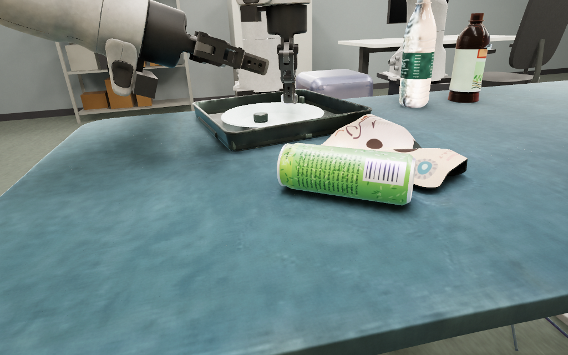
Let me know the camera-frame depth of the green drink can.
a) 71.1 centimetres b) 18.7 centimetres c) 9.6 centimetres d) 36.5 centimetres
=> d
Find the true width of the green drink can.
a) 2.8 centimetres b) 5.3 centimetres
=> b
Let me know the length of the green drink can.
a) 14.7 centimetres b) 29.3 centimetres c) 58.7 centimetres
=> a
